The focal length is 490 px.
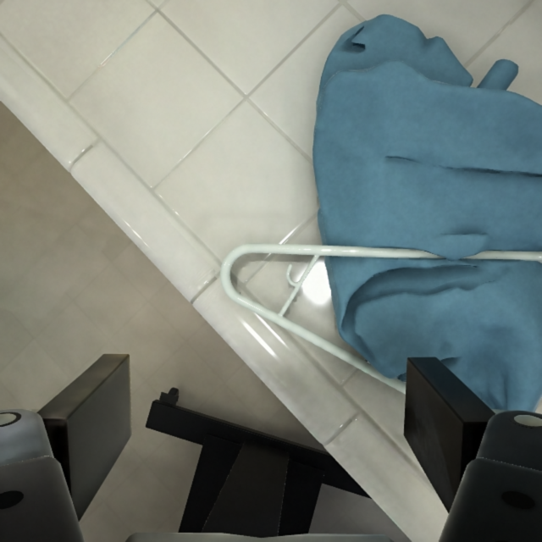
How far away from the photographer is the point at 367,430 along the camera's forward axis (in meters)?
0.38

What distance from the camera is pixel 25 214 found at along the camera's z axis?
139.0 centimetres

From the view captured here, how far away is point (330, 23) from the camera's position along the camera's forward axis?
1.328 feet

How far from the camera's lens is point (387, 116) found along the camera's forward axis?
318 millimetres

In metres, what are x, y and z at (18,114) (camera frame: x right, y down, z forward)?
(-0.220, -0.136, 0.427)

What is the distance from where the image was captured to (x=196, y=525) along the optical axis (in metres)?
1.18

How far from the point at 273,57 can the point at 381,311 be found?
23.0 centimetres

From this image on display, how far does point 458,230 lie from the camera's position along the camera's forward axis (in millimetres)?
324

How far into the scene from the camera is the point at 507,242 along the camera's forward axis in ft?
1.05

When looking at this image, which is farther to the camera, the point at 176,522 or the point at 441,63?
the point at 176,522

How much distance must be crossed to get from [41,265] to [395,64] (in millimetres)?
1292

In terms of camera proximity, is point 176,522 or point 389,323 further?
point 176,522

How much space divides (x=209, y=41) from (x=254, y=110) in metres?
0.07

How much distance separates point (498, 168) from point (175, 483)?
124.9cm

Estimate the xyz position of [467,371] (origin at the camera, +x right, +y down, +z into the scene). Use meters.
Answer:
(0.134, 0.069, 0.335)

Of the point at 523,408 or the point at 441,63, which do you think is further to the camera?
the point at 441,63

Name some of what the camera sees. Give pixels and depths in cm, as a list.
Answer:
- white hanger (281,319): 35.1 cm

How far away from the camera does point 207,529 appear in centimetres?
71.9
